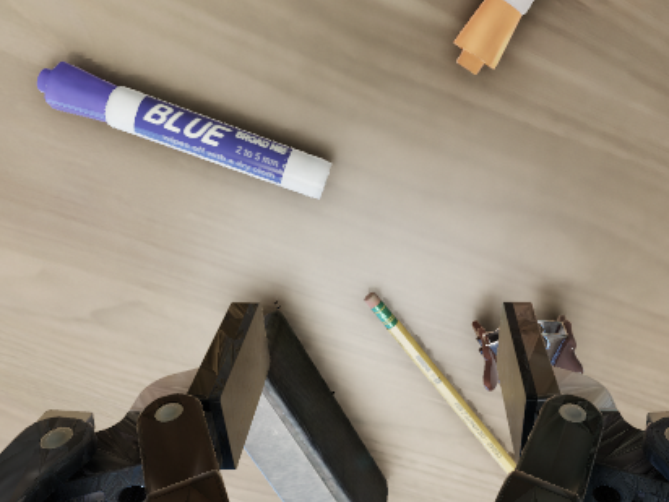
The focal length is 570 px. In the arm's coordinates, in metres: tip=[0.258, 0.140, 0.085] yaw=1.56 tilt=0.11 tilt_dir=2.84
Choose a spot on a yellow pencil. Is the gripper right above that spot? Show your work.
Yellow pencil: pixel (421, 363)
Spot straight below the gripper: (385, 201)
Gap right in the image ≈ 0.017 m
Gap up in the image ≈ -0.083 m
Image right, in the arm's axes = (cos(yaw), sin(yaw)) = (cos(1.56), sin(1.56)) = (0.011, 1.000)
Image up, in the arm's axes = (-sin(yaw), cos(yaw)) = (-1.000, 0.011)
Move = gap right × image right + gap up × image up = 0.017 × (0.011, 1.000) + (-0.083) × (-1.000, 0.011) = (0.083, 0.016) m
Goal = tip + move = (0.258, 0.140) + (0.083, 0.016) = (0.341, 0.156) m
Distance to move = √(0.083² + 0.016²) = 0.085 m
Lined up (within 0.02 m)? 0.085 ≥ 0.02, so no
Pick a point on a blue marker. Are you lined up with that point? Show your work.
Blue marker: pixel (237, 156)
Spot straight below the gripper: (385, 201)
Gap right in the image ≈ -0.061 m
Gap up in the image ≈ 0.025 m
Image right, in the arm's axes = (cos(yaw), sin(yaw)) = (cos(1.56), sin(1.56)) = (0.011, 1.000)
Image up, in the arm's axes = (-sin(yaw), cos(yaw)) = (-1.000, 0.011)
Move = gap right × image right + gap up × image up = -0.061 × (0.011, 1.000) + 0.025 × (-1.000, 0.011) = (-0.026, -0.061) m
Goal = tip + move = (0.258, 0.140) + (-0.026, -0.061) = (0.232, 0.079) m
Distance to move = √((-0.026)² + (-0.061)²) = 0.066 m
Lined up (within 0.02 m)? 0.066 ≥ 0.02, so no
